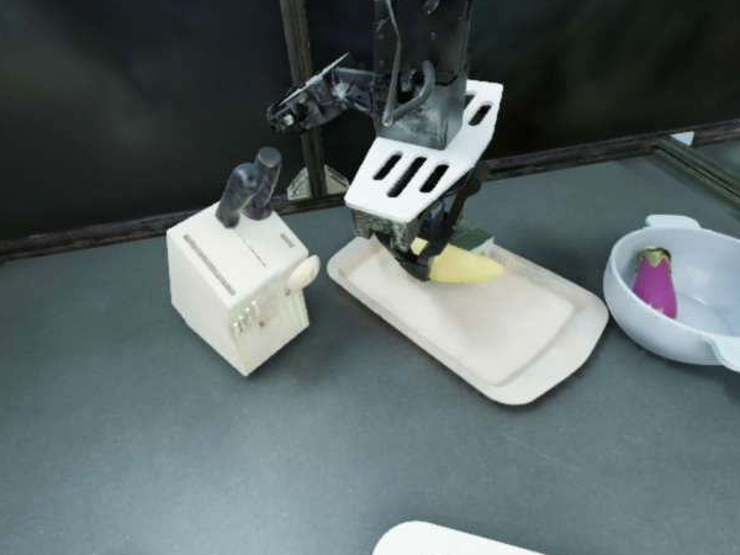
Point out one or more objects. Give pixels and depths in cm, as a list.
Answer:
- cream utensil (308, 267): 27.8 cm
- blue-grey bowl (730, 328): 34.8 cm

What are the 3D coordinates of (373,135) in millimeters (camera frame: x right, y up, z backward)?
(1, 165, -483)

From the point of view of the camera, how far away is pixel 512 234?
0.452 m

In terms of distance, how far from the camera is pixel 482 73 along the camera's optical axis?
466mm

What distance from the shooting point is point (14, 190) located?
42.4 centimetres

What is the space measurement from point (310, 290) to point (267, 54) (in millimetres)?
236

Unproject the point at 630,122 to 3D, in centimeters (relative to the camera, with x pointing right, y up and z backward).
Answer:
(32.2, 19.3, -55.5)

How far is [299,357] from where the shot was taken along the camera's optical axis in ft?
1.122

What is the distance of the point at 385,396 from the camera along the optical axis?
0.314 metres

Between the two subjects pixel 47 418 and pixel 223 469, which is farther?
pixel 47 418

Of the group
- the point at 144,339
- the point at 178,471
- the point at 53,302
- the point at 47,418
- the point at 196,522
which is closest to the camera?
the point at 196,522

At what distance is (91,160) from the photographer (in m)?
0.425

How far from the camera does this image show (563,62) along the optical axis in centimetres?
47.9

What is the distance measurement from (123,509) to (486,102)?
0.365m

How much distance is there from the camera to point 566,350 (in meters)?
0.326

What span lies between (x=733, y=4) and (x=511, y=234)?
338 millimetres

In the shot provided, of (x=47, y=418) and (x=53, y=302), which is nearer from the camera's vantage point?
(x=47, y=418)

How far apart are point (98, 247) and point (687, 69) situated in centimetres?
72.5
